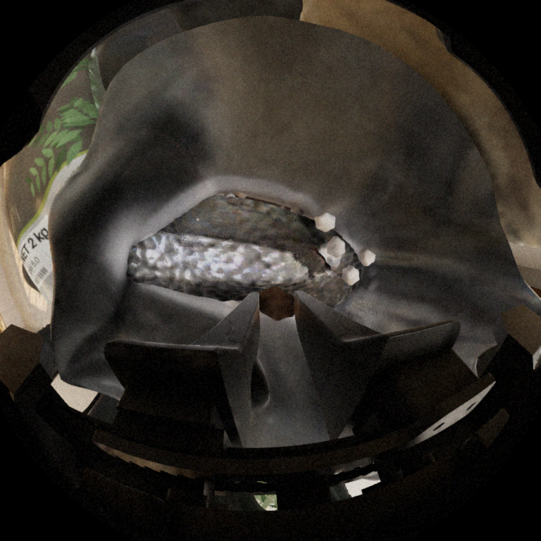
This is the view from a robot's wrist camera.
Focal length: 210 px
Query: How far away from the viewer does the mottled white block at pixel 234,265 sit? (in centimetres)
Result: 12.7 cm
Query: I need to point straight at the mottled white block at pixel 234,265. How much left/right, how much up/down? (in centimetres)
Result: 2.3 cm left and 1.2 cm up
